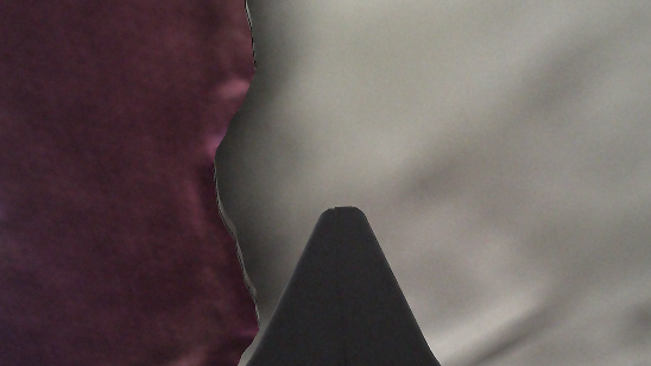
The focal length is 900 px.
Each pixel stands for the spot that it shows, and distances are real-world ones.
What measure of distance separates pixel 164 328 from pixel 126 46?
0.051 m

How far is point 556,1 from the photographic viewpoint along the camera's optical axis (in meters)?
0.116

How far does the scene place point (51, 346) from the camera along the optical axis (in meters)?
0.138

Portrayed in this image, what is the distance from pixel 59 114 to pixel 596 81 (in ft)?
0.237

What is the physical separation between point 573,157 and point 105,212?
6.8cm

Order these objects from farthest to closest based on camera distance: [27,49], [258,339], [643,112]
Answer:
[258,339] → [643,112] → [27,49]

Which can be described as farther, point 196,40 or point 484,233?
point 484,233

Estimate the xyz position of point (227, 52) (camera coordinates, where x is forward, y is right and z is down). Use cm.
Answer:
(10.6, -1.1, -1.5)

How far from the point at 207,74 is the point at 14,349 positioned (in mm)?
59

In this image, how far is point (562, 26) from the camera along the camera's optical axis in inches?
4.69

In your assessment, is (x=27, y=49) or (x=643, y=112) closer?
(x=27, y=49)

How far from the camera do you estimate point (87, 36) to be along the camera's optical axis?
103 mm

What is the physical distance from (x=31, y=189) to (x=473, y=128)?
0.200 ft

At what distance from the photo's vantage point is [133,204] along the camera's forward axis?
120mm

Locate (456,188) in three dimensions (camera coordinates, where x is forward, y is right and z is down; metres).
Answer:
(0.137, 0.020, 0.001)

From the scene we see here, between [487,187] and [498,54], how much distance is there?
0.024 metres

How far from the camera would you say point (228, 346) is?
0.142 m

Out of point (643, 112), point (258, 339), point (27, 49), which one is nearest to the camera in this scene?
point (27, 49)

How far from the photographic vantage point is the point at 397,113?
0.414ft

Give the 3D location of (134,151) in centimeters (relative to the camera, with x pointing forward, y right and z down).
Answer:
(11.4, -2.4, -0.4)

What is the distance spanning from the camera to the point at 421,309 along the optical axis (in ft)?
0.510

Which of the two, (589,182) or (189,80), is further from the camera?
(589,182)

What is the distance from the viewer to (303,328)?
0.079 metres
